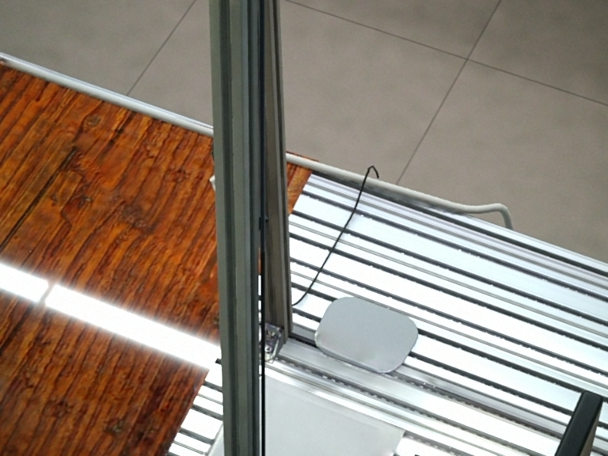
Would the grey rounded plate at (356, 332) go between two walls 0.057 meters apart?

no

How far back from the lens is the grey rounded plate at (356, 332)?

about 2.5 meters

